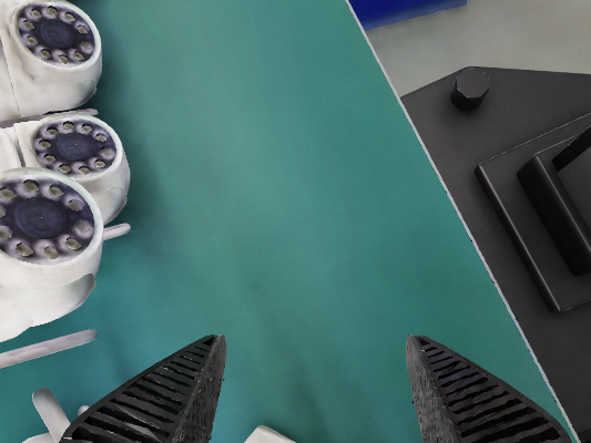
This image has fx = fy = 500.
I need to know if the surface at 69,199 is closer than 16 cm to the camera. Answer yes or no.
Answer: no
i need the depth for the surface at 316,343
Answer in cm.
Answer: 35.4 cm
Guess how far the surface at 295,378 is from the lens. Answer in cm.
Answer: 35.1 cm
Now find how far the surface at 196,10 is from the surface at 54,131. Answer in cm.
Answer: 16.0 cm
